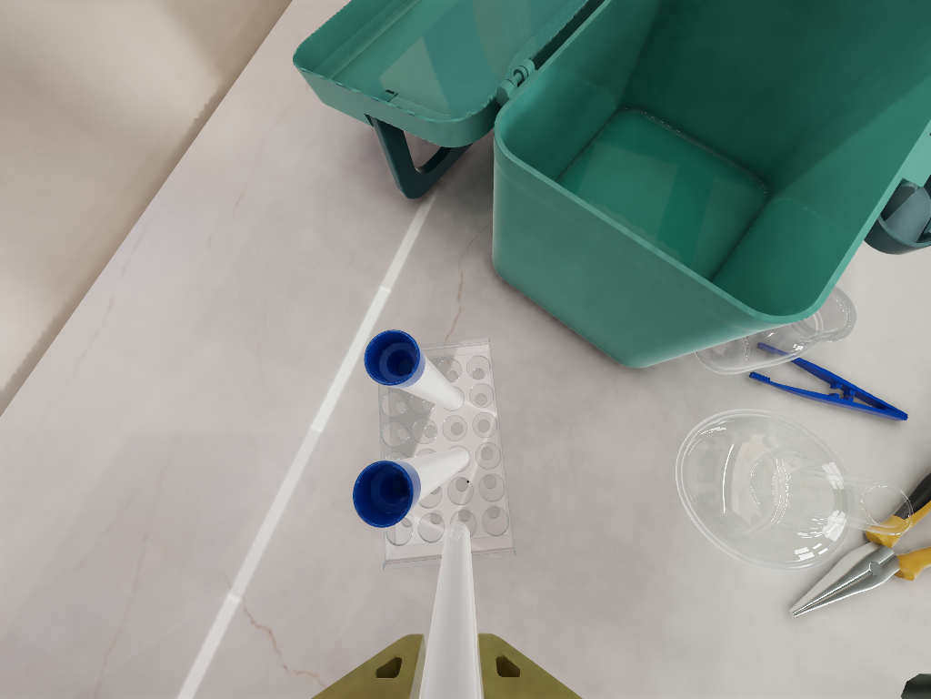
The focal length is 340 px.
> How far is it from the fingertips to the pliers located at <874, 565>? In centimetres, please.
28.2 cm
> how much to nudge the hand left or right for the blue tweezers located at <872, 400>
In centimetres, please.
right by 28.3 cm
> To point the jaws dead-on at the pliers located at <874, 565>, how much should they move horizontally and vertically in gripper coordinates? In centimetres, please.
right by 25.1 cm, then down by 8.7 cm
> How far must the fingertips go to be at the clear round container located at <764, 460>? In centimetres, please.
19.2 cm
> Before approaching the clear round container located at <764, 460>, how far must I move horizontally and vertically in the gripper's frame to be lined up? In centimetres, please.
right by 16.5 cm, then down by 1.4 cm
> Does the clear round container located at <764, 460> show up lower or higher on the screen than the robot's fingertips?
higher
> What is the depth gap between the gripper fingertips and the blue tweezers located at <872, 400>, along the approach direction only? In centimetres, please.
15.1 cm
